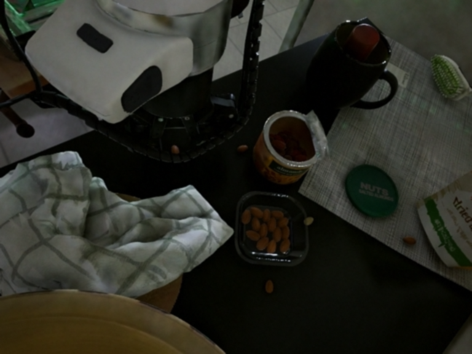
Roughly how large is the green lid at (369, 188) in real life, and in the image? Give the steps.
Actual size ~ 8.4 cm
Opposite edges: (355, 167), (387, 215)
Size in pixels = sqrt((387 - 355)**2 + (215 - 167)**2) = 58 px
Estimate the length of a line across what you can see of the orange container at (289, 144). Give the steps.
Actual size ~ 10.6 cm
Opposite edges: (253, 163), (323, 128)
Size in pixels = sqrt((323 - 253)**2 + (163 - 128)**2) = 78 px
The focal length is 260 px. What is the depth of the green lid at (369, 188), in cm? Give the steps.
Depth = focal length * actual size / size in pixels = 260 * 8.4 / 58 = 37.7 cm
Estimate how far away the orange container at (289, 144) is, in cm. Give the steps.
Depth = focal length * actual size / size in pixels = 260 * 10.6 / 78 = 35.3 cm
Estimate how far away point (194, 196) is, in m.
0.32
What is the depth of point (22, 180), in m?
0.24
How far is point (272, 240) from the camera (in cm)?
34.5
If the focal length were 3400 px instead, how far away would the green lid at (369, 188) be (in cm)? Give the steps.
Depth = focal length * actual size / size in pixels = 3400 * 8.4 / 58 = 492.4 cm
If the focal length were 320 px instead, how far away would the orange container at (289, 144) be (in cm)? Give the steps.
Depth = focal length * actual size / size in pixels = 320 * 10.6 / 78 = 43.5 cm
